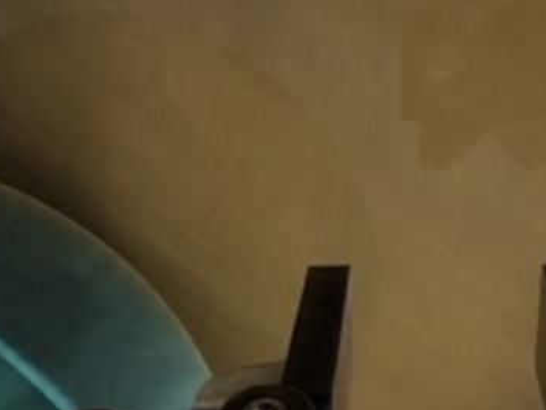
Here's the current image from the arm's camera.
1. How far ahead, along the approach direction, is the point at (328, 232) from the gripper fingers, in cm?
Around 5.2 centimetres.
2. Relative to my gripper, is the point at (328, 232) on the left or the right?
Left.
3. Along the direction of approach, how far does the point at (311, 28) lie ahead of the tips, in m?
Around 0.052 metres.
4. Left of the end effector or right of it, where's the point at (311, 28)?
Left.
